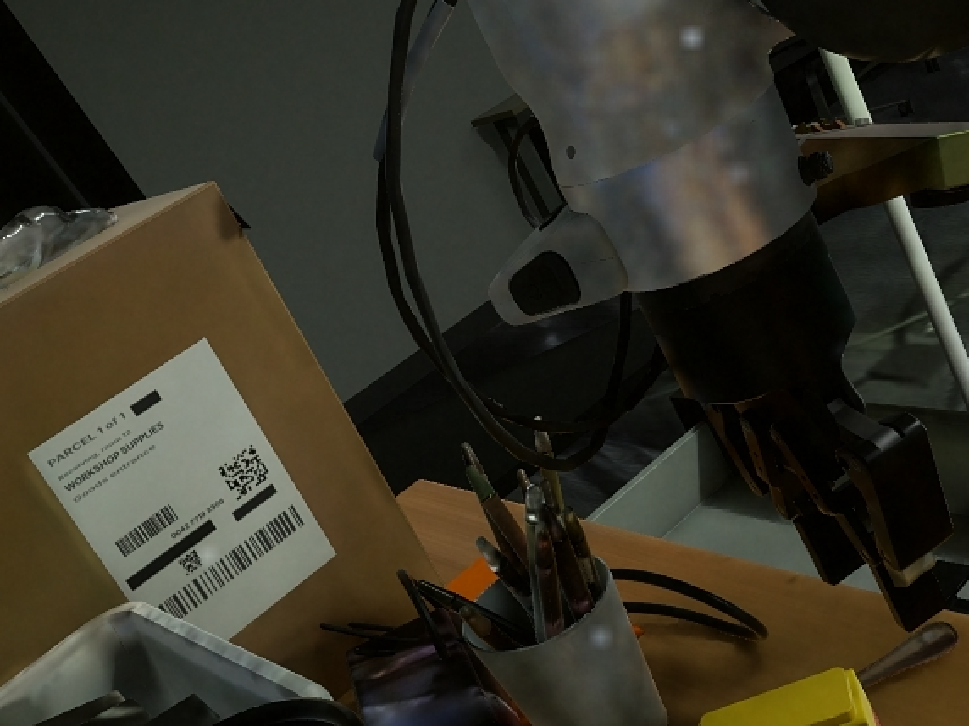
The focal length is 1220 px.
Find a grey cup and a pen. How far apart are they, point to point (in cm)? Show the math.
Grey cup: pixel (609, 721), depth ~ 55.6 cm
Pen: pixel (578, 589), depth ~ 53.4 cm
Offset in the image plane ~ 6.6 cm
Depth offset = 55.6 - 53.4 = 2.2 cm
Distance = sqrt(offset in the image plane**2 + depth offset**2) = sqrt(6.6**2 + 2.2**2) = 7.0 cm
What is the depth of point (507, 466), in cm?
151.1
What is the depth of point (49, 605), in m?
0.663
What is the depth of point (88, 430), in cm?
66.5
